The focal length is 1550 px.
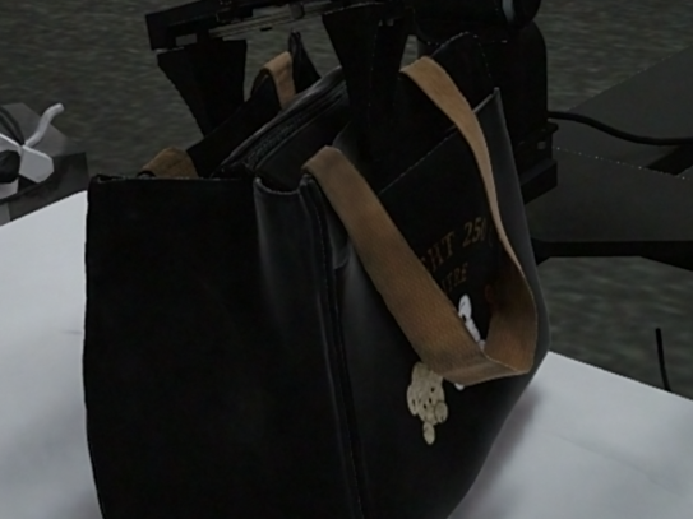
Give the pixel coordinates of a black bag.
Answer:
[400, 324]

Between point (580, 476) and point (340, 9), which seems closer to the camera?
point (340, 9)

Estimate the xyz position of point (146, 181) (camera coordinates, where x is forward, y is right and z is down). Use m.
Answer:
(0.690, -0.090, -0.035)

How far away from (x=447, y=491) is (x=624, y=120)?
0.615m

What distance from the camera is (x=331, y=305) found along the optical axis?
2.156 ft

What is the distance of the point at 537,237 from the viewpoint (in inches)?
41.90

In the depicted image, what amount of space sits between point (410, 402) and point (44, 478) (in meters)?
0.242

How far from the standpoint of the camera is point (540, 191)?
1126mm

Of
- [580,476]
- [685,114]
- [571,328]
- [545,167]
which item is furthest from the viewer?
[571,328]

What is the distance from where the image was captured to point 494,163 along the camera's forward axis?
81.6 centimetres

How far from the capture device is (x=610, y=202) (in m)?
1.111

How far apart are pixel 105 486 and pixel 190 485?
53mm

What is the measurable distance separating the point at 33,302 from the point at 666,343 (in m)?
1.594

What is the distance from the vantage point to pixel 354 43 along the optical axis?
72.4 centimetres

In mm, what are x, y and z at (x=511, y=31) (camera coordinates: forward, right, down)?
(1064, 111, -155)

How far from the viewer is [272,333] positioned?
69.8 centimetres

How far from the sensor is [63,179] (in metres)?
2.586
